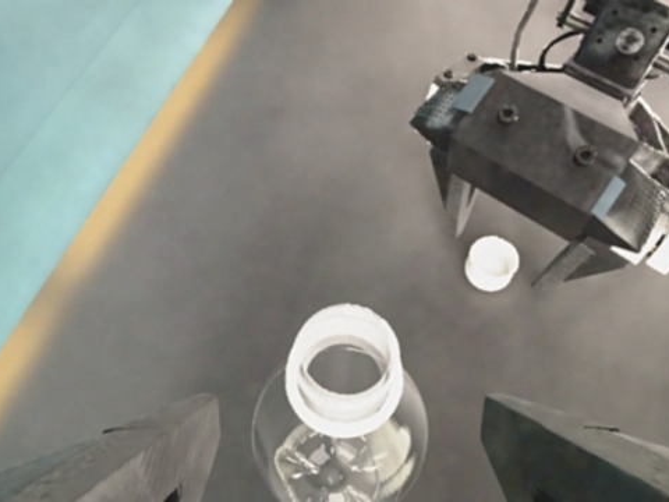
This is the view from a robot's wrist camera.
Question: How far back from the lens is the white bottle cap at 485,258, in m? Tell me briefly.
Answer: 0.385 m, roughly.

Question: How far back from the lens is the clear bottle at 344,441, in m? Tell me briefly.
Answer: 0.160 m, roughly.

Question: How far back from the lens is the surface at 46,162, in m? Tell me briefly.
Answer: 0.360 m, roughly.

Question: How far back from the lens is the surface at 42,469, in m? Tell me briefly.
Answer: 0.080 m, roughly.

